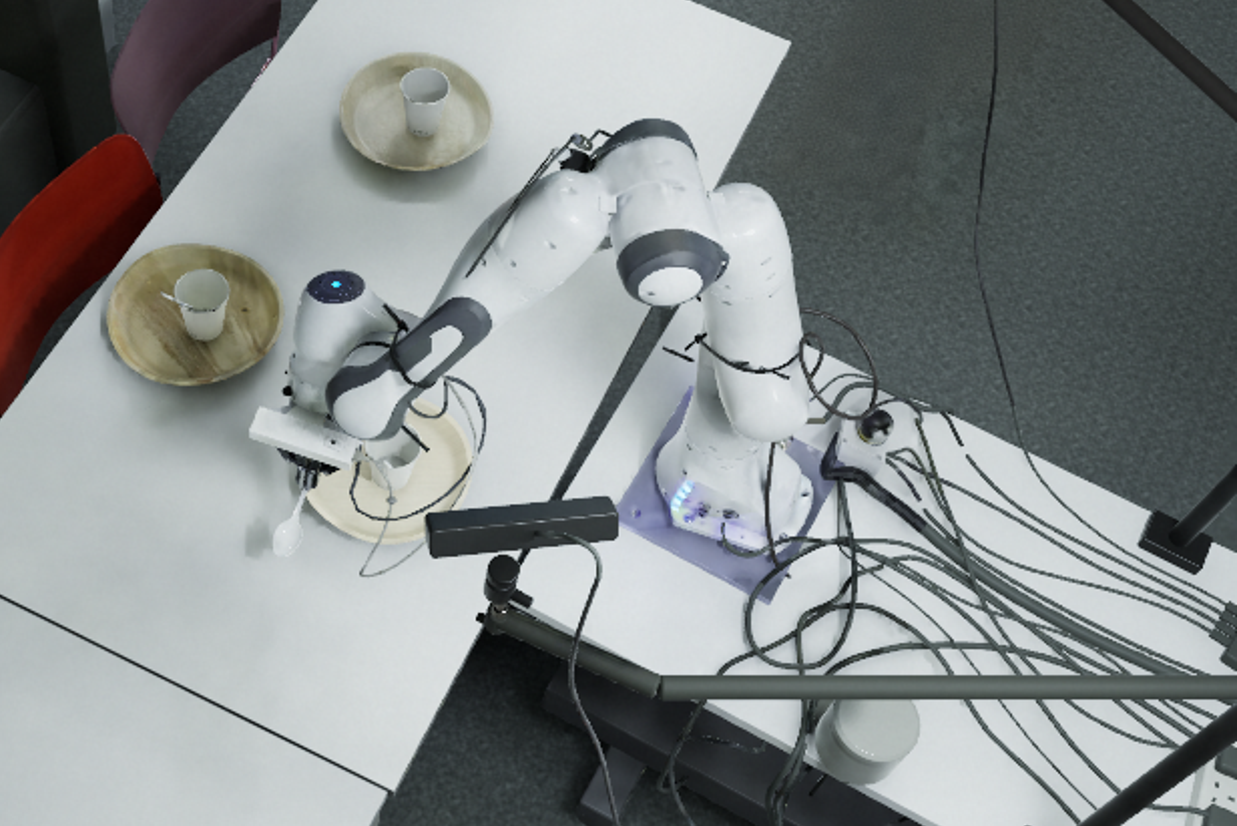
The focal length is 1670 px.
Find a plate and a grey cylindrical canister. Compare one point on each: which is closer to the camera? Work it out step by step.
Plate: pixel (368, 117), depth ≈ 269.7 cm
Grey cylindrical canister: pixel (854, 754), depth ≈ 209.4 cm
Depths: 209.4 < 269.7
Closer: grey cylindrical canister
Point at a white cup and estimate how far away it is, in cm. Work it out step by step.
Position in the image: (193, 290)
Edges: (201, 269), (201, 339)
Apparent size = 339 - 269 = 70 px
Physical size ≈ 10.3 cm
Distance from the camera = focal length · physical size / apparent size = 1670 · 10.3 / 70 = 245.7 cm
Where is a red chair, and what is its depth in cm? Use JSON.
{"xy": [125, 191], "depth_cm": 267.8}
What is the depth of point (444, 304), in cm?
184.7
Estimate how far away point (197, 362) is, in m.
2.44
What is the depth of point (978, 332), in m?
3.51
